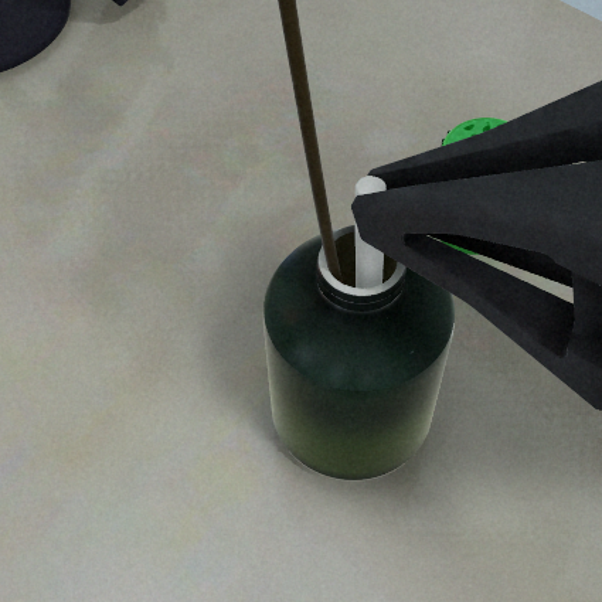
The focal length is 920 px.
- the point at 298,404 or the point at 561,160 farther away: the point at 298,404
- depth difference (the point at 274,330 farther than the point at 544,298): 5.3 cm
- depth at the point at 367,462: 32.2 cm
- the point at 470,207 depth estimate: 20.7 cm
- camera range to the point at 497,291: 23.2 cm
